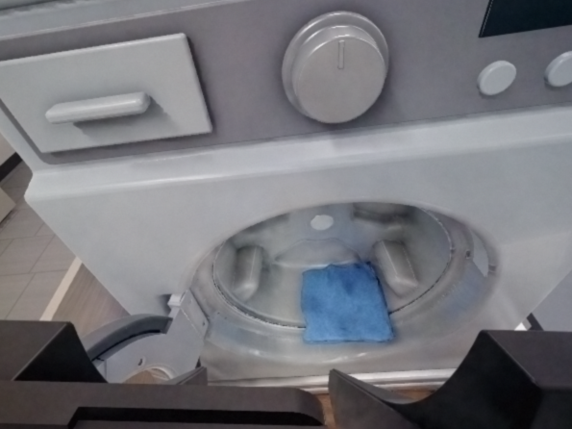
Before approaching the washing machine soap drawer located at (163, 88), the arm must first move 0.051 m left and 0.131 m up.
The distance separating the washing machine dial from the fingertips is 0.139 m.
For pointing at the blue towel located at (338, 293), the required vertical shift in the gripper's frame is down.
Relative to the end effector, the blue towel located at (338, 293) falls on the right.
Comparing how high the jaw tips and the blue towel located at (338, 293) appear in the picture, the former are lower.
